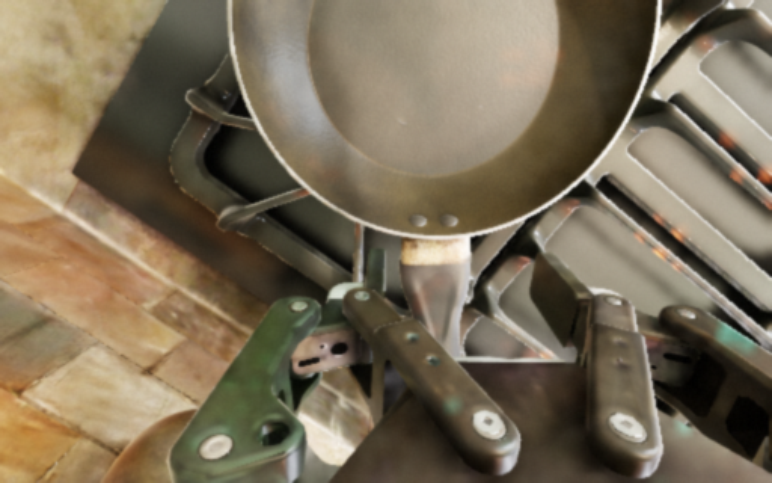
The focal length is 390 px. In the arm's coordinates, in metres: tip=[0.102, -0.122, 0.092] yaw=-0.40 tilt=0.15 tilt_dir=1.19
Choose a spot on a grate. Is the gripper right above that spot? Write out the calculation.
Grate: pixel (695, 85)
Going straight down, the gripper lands at: (443, 241)
Error right in the picture ≈ 0.168 m
Error up in the picture ≈ 0.094 m
Picture right, in the arm's axes = (cos(yaw), sin(yaw)) = (cos(-0.40), sin(-0.40)) = (0.921, -0.389)
Picture up, in the arm's axes = (-sin(yaw), cos(yaw)) = (0.389, 0.921)
Move = error right × picture right + error up × picture up = 0.168 × (0.921, -0.389) + 0.094 × (0.389, 0.921) = (0.191, 0.021) m
Goal = tip + move = (0.102, -0.122) + (0.191, 0.021) = (0.293, -0.101) m
Length of the move = √(0.191² + 0.021²) = 0.192 m
Lined up (within 0.02 m)? 0.192 ≥ 0.02, so no
